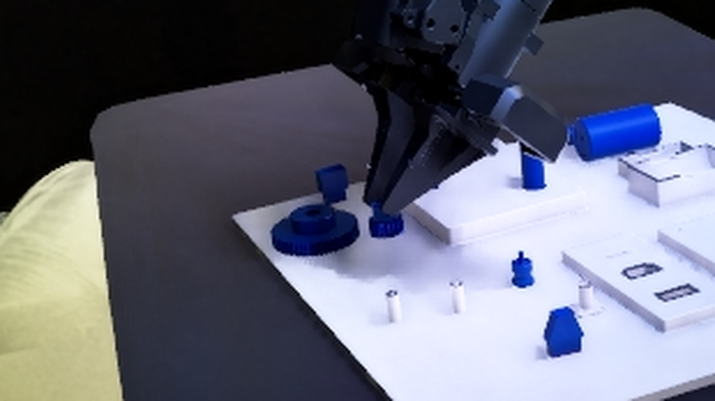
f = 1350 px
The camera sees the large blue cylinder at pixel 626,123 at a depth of 102.2cm.
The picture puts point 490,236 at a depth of 92.8cm.
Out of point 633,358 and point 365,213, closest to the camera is point 633,358.
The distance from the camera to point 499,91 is 78.4cm.
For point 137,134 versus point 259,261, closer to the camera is point 259,261.
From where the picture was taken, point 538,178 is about 95.6cm away.
